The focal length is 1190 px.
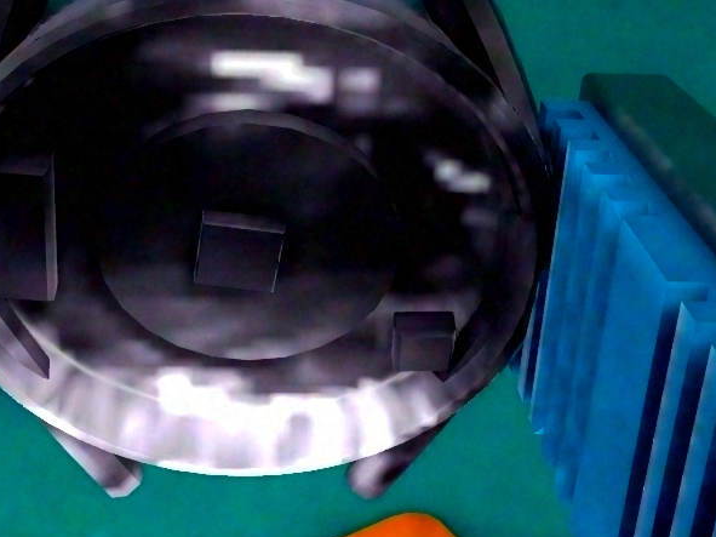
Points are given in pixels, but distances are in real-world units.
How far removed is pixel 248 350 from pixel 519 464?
0.098 meters

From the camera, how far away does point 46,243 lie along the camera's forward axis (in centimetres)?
7.9

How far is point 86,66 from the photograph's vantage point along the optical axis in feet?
0.240

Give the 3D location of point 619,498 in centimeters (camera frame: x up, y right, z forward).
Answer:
(-1.2, 1.3, 6.2)

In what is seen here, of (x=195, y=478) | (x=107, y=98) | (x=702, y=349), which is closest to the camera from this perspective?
(x=702, y=349)

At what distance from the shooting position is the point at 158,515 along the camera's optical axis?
17.7 cm

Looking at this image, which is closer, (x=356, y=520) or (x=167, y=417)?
(x=167, y=417)

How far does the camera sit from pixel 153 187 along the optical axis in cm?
7.7

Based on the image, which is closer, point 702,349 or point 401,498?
point 702,349

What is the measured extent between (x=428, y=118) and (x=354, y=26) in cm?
1.1

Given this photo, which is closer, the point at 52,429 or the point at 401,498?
the point at 52,429

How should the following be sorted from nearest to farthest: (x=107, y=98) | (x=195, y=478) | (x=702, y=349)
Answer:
(x=702, y=349), (x=107, y=98), (x=195, y=478)

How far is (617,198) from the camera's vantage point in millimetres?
66

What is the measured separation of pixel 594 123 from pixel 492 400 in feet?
0.308

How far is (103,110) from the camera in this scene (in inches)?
2.96

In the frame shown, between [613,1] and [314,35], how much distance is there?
6.3 centimetres

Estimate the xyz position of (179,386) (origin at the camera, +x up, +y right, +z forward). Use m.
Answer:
(-0.009, -0.014, 0.092)

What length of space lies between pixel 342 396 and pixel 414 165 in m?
0.022

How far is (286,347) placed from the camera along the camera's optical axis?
0.286 ft

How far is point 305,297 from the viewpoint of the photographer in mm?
84

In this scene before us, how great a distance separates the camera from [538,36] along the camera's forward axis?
0.424ft

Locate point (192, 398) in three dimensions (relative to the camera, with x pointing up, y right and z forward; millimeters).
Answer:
(-10, -13, 93)
